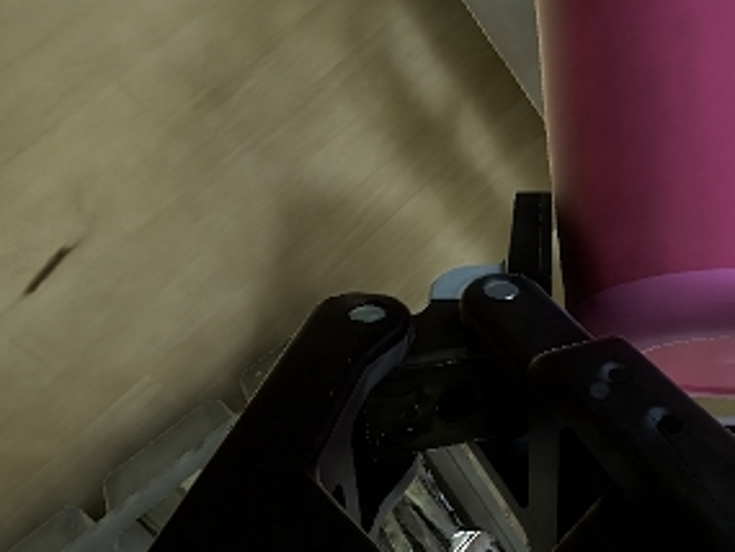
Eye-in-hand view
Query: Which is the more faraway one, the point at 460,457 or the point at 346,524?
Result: the point at 460,457
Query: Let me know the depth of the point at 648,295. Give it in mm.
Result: approximately 121 mm
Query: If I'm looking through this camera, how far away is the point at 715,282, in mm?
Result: approximately 115 mm
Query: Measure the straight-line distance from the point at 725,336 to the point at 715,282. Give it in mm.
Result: approximately 11 mm
